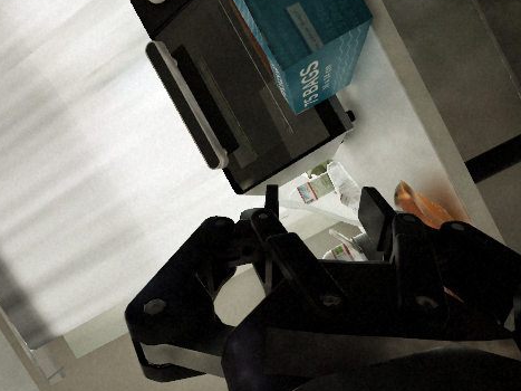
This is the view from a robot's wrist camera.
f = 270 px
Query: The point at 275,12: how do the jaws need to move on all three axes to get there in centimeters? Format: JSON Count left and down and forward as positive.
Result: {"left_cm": 2.6, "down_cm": -11.1, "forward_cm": 11.9}
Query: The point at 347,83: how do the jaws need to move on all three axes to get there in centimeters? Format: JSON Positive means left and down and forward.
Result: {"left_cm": -6.3, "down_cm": -5.4, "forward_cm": 20.8}
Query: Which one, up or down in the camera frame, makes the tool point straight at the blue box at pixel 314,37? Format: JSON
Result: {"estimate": "up"}
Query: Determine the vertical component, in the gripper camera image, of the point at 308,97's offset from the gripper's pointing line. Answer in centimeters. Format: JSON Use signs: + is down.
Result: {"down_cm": -4.0}
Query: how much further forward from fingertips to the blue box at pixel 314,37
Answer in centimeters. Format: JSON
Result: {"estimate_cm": 10.2}
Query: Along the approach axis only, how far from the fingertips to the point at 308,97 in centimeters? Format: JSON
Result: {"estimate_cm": 17.7}
